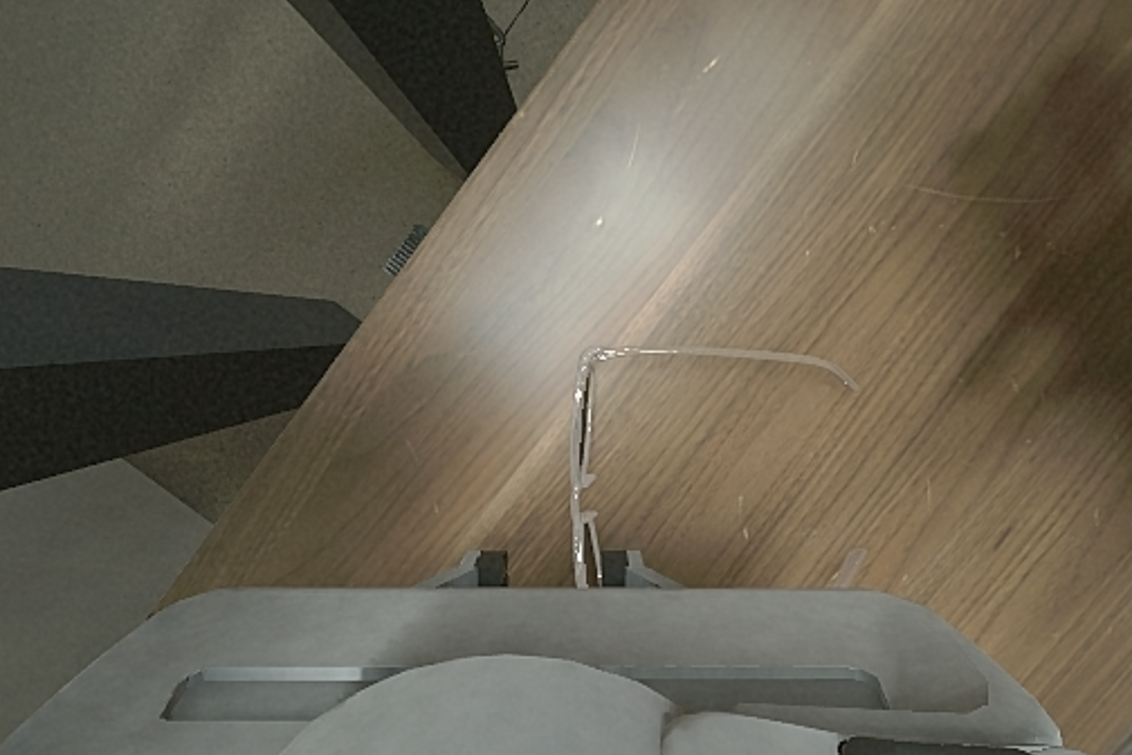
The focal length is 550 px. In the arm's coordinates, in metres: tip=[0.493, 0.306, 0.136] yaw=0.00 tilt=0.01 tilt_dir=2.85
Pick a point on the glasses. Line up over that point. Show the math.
Glasses: pixel (580, 529)
Spot straight below the gripper: (564, 498)
Gap right in the image ≈ 0.009 m
Gap up in the image ≈ -0.001 m
Image right, in the arm's axes = (cos(yaw), sin(yaw)) = (cos(0.00), sin(0.00)) = (1.000, 0.000)
Image up, in the arm's axes = (-sin(yaw), cos(yaw)) = (0.000, 1.000)
Move = gap right × image right + gap up × image up = 0.009 × (1.000, 0.000) + (-0.001) × (0.000, 1.000) = (0.009, -0.001) m
Target = tip + move = (0.493, 0.306) + (0.009, -0.001) = (0.502, 0.305) m
Length of the move = √(0.009² + (-0.001)²) = 0.009 m
Lined up before the move (within 0.02 m)? 0.009 < 0.02, so yes
